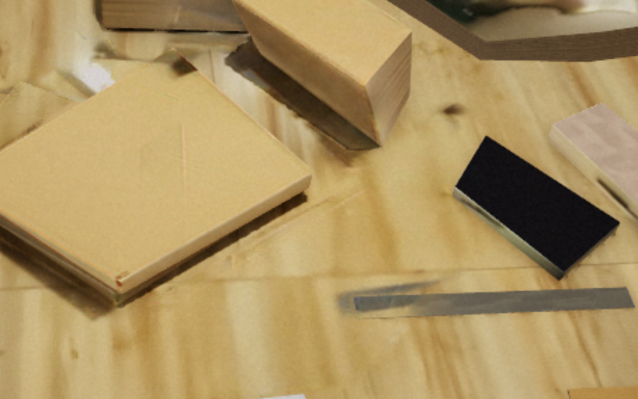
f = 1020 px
The camera sees the pale pink block at (607, 162) at a depth of 106.3 centimetres.
The distance from the grey ruler at (370, 308) to the pale pink block at (607, 162) is 32.7 centimetres.
The black rectangular slab at (541, 200) sits 102.2 centimetres from the camera.
